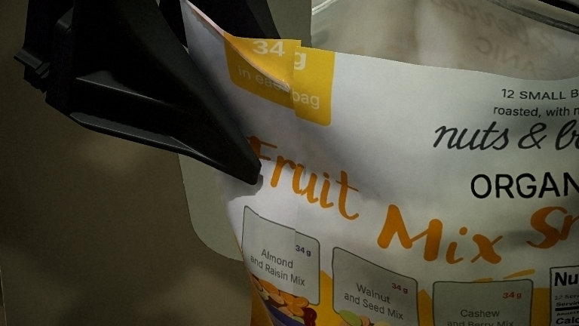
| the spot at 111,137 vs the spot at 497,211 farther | spot at 111,137 |
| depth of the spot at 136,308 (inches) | 41.6 |
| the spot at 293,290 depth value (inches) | 34.8 |
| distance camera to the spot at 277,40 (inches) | 32.0 |
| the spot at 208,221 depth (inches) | 55.1 |
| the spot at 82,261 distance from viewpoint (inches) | 42.4 |
